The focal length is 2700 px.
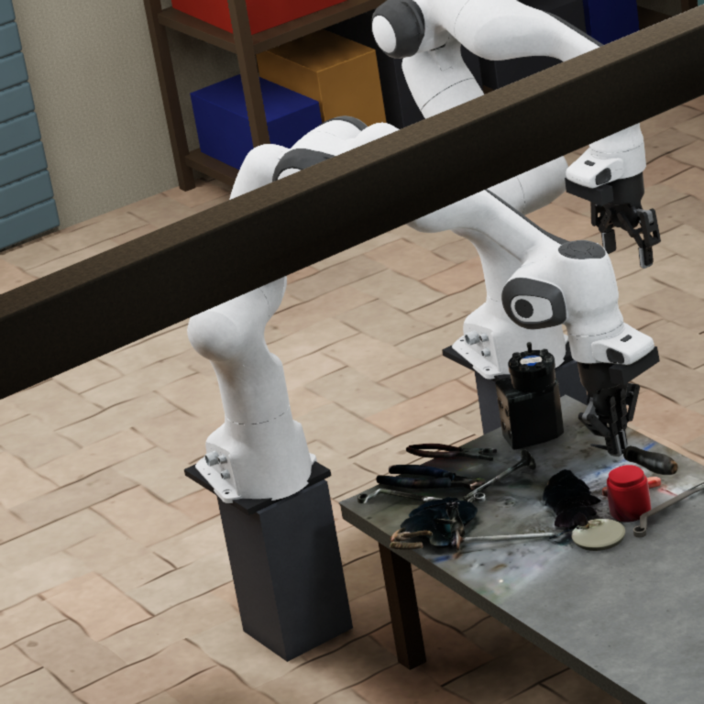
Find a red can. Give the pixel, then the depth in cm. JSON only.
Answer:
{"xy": [623, 489], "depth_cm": 427.1}

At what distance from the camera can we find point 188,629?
476.7 cm

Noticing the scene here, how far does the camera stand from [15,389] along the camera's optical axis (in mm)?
2550

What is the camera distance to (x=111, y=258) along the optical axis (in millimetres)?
2601

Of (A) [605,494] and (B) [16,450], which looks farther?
(B) [16,450]

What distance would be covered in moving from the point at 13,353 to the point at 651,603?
5.794 ft

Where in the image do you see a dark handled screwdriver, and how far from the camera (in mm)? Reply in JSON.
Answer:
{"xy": [648, 460], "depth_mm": 4167}

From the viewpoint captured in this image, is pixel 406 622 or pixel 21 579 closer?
pixel 406 622

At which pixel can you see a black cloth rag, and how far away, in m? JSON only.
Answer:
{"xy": [572, 510], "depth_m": 4.322}

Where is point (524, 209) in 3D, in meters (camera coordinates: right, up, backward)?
(0.299, 0.246, -4.663)

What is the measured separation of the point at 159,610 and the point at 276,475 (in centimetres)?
47.1

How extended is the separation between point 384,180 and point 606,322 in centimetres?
142.8

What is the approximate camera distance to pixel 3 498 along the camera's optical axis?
5.293 metres

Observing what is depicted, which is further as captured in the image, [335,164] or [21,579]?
[21,579]

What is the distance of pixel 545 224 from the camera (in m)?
6.161

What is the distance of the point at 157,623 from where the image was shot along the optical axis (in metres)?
4.797

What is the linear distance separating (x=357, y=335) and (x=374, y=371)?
187 millimetres

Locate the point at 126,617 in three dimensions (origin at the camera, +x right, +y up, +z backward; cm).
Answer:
(-40.3, -47.5, -483.0)

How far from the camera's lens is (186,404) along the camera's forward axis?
556.1 centimetres

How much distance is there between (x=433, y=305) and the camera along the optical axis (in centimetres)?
584.4
